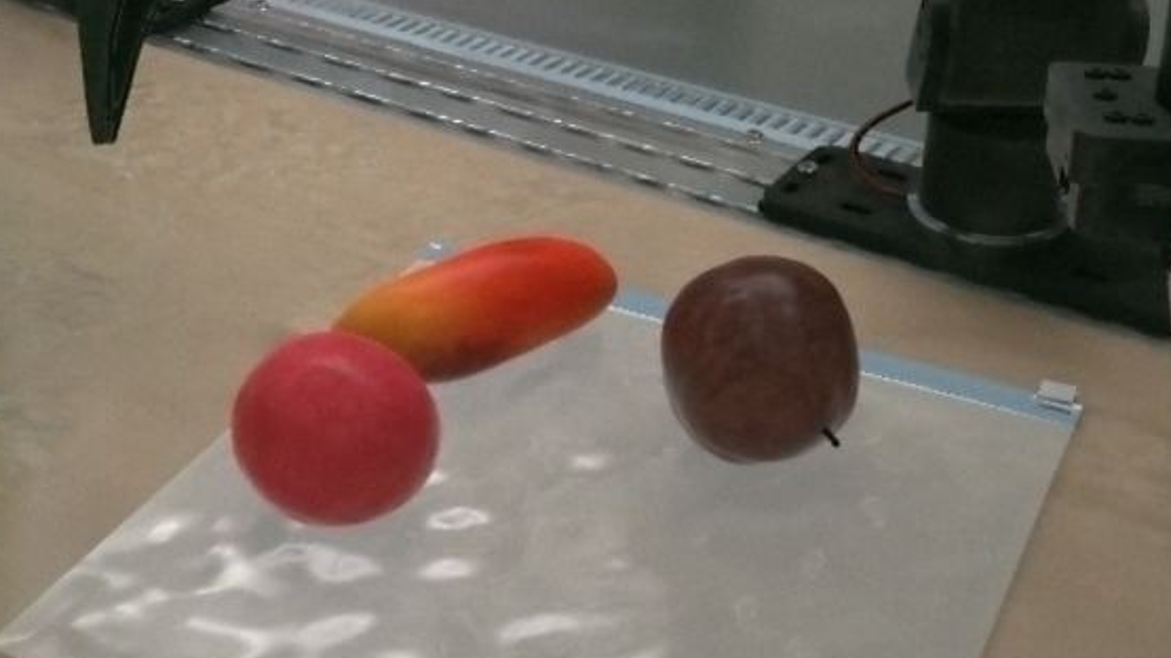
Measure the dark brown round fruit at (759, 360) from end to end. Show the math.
Real span: about 7.5 cm
Endpoints: (745, 257), (774, 461)
Apparent span = sqrt((774 - 745)^2 + (461 - 257)^2) = 206 px
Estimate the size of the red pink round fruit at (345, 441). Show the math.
Real span: about 7.2 cm
Endpoints: (261, 358), (407, 503)
Apparent span = sqrt((407 - 261)^2 + (503 - 358)^2) = 206 px
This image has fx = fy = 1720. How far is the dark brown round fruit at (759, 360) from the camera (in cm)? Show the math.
Distance = focal length * real span / apparent span = 1720 * 7.5 / 206 = 62.6 cm
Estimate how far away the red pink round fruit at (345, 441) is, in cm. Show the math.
Distance = focal length * real span / apparent span = 1720 * 7.2 / 206 = 60.1 cm
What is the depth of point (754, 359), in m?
0.605
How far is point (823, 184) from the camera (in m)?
0.827
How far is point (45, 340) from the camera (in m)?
0.749
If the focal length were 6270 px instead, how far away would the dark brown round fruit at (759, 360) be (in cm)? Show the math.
Distance = focal length * real span / apparent span = 6270 * 7.5 / 206 = 228.3 cm
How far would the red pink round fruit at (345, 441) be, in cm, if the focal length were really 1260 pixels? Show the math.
Distance = focal length * real span / apparent span = 1260 * 7.2 / 206 = 44.0 cm
